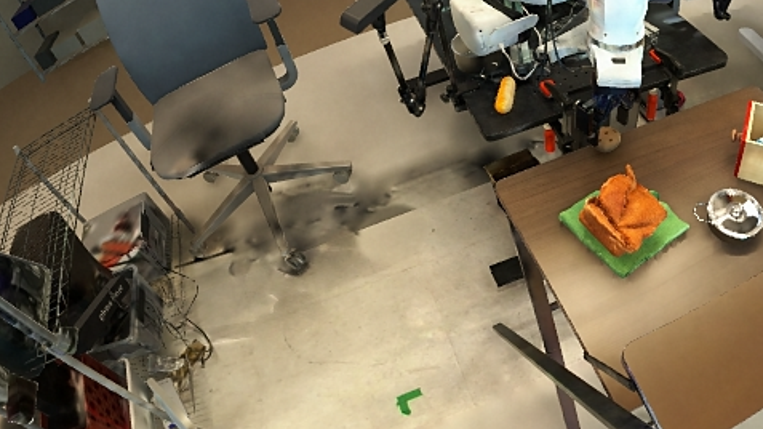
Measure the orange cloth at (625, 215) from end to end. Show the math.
Actual size ≈ 10.0 cm
Edge pixels: (600, 188), (646, 238)
Size in pixels = sqrt((646 - 600)^2 + (238 - 188)^2) = 68 px
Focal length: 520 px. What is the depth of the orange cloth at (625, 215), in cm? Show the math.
Distance from the camera = focal length * actual size / size in pixels = 520 * 10.0 / 68 = 76.5 cm
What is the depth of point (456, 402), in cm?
139.9
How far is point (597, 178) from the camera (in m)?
0.87
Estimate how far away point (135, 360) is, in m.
1.63
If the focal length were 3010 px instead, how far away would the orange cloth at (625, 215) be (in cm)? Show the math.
Distance from the camera = focal length * actual size / size in pixels = 3010 * 10.0 / 68 = 442.6 cm
